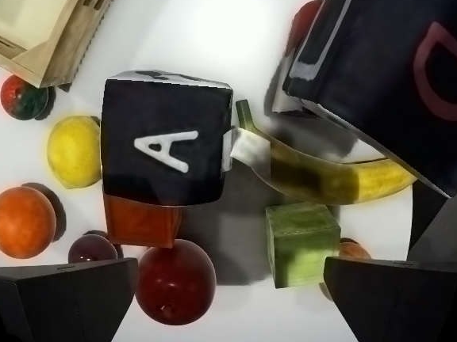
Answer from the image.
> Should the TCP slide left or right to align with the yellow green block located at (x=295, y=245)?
right
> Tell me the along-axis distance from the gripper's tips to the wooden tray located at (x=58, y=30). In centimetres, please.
7.9 cm
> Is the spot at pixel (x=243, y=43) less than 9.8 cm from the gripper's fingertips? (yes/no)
no
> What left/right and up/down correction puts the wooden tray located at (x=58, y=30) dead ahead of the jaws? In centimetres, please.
left 11.8 cm / up 12.9 cm
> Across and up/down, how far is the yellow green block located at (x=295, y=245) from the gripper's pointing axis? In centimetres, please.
right 5.5 cm / down 3.6 cm
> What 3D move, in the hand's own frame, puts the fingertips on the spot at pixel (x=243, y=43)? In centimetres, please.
right 1.4 cm / up 12.4 cm / forward 13.2 cm
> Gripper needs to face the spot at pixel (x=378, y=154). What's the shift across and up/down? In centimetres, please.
right 14.3 cm / up 3.4 cm
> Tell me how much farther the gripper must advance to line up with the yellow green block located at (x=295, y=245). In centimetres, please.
10.7 cm
